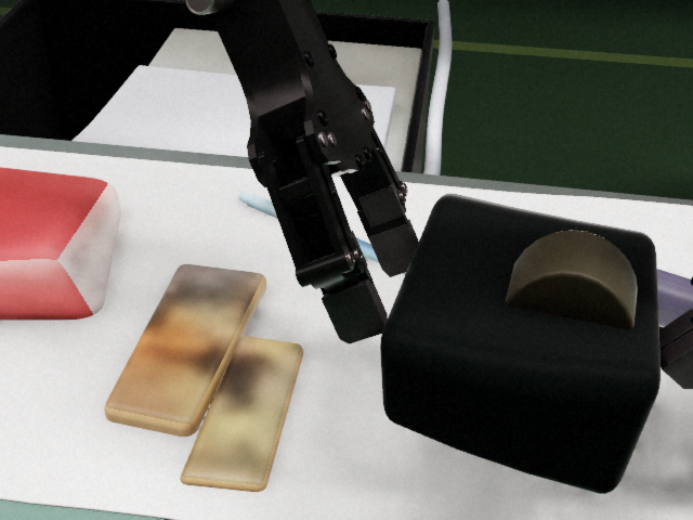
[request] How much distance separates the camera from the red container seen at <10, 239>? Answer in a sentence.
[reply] I'd say 45.5 centimeters.
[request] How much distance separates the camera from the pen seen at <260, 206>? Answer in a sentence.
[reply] I'd say 54.8 centimeters.
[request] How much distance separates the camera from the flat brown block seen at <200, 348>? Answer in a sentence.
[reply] I'd say 44.4 centimeters.
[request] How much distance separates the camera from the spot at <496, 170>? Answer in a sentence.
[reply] I'd say 198.3 centimeters.
